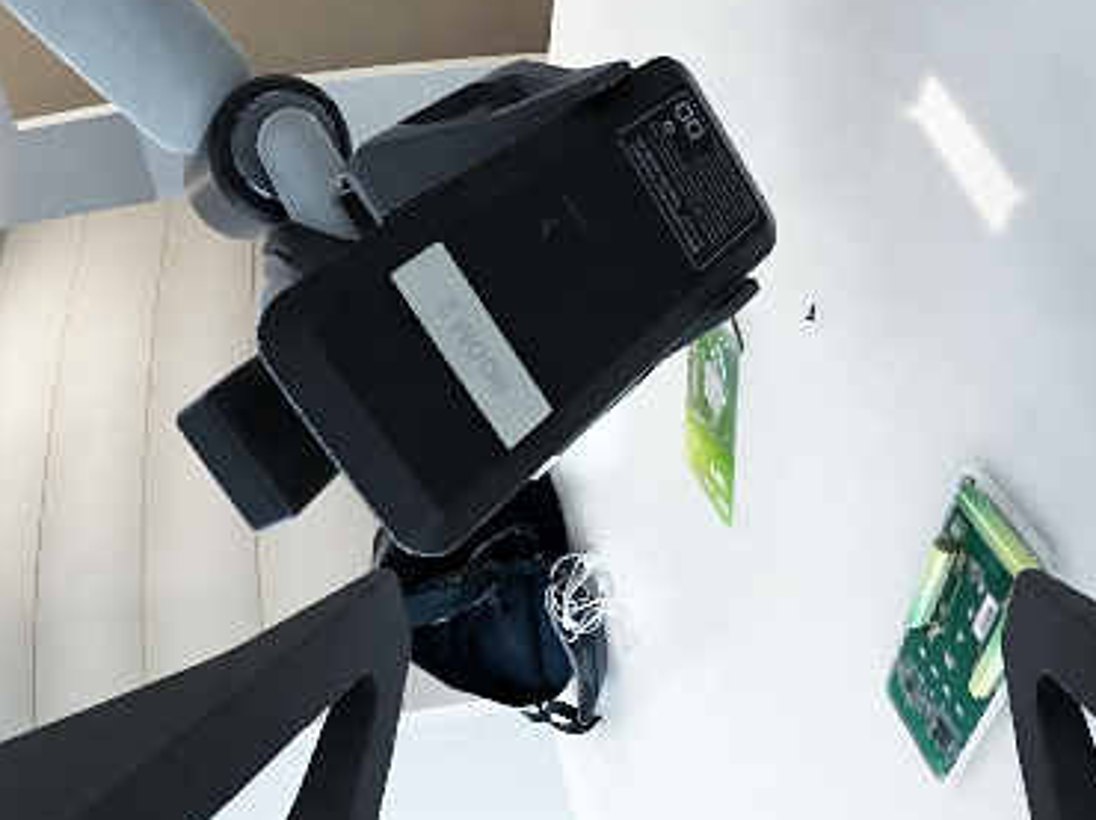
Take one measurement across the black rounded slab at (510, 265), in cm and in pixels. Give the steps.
Actual size: about 5.7 cm
Edges: (450, 180), (608, 405)
Apparent size = sqrt((608 - 450)^2 + (405 - 180)^2) = 275 px
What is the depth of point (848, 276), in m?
0.340
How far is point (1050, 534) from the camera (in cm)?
23.9
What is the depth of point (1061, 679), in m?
0.092
